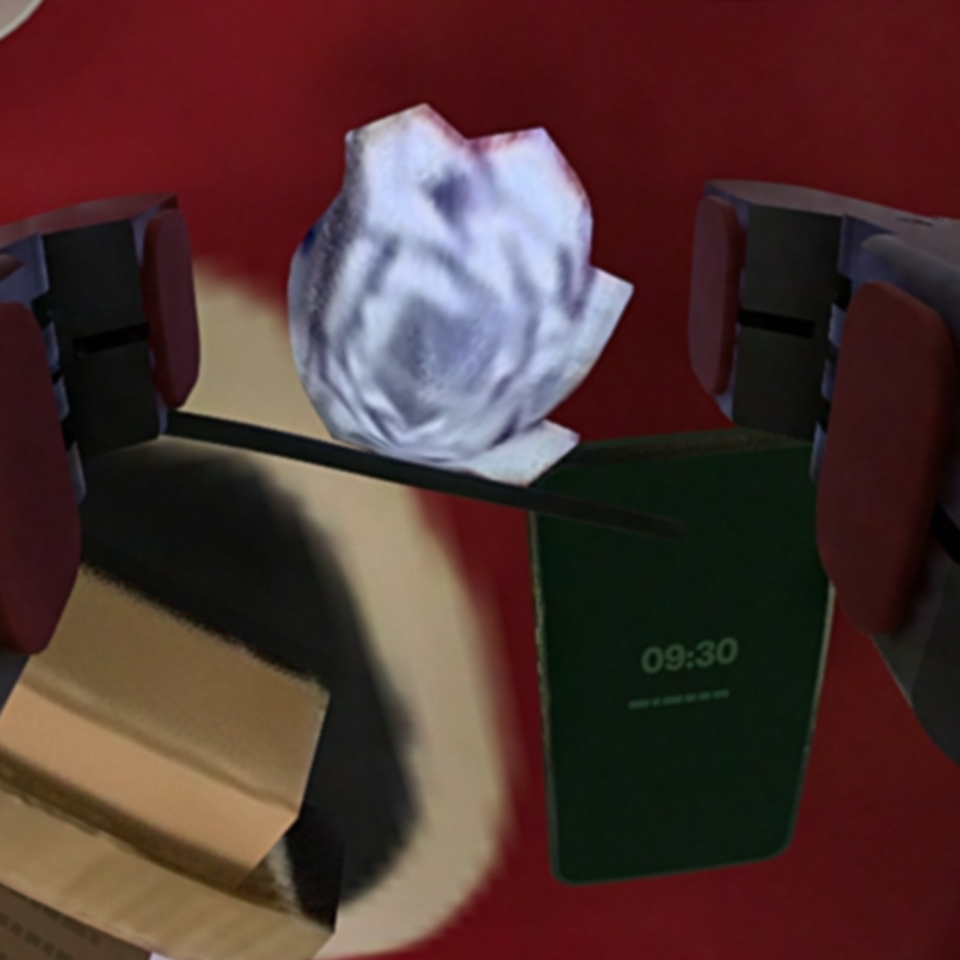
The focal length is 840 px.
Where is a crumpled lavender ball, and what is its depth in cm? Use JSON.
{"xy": [397, 290], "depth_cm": 15.2}
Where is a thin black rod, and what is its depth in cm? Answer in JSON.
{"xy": [245, 436], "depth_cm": 14.6}
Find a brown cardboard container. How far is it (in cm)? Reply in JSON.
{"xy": [264, 954], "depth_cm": 20.5}
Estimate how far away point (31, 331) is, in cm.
8.2
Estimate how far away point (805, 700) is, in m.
0.21
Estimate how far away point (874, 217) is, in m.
0.10
